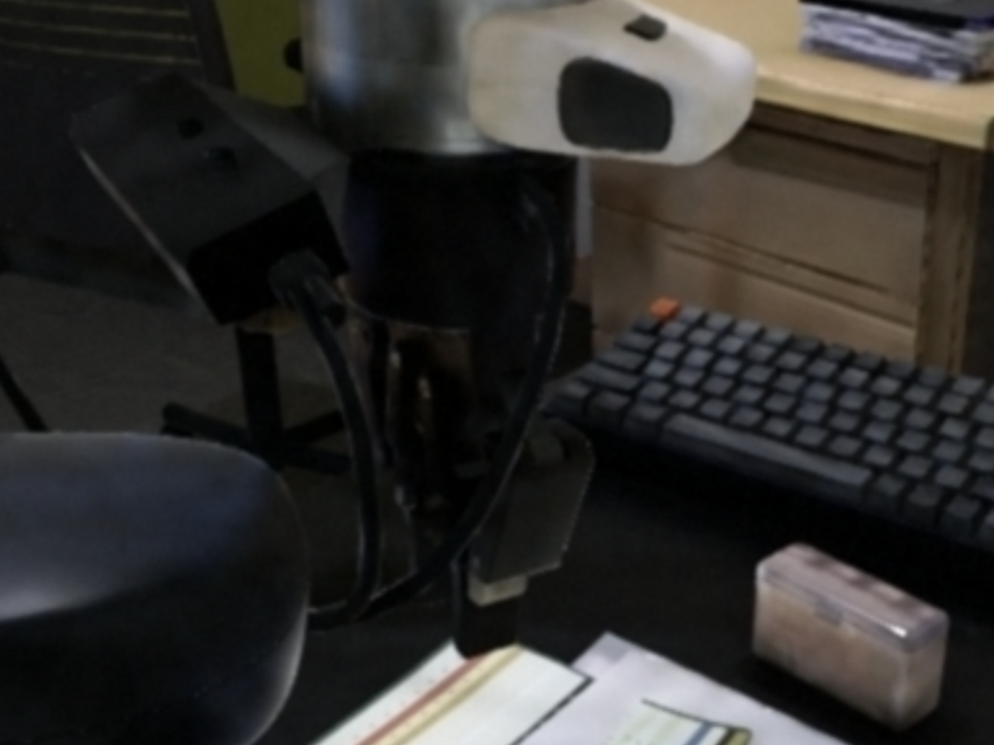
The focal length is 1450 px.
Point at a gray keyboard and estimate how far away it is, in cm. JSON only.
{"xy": [884, 485], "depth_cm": 69.5}
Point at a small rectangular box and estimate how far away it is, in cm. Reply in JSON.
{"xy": [835, 640], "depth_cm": 58.9}
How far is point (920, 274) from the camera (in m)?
1.530
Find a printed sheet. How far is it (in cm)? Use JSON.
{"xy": [601, 661], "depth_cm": 61.1}
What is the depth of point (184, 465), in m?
0.247
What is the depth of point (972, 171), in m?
1.456
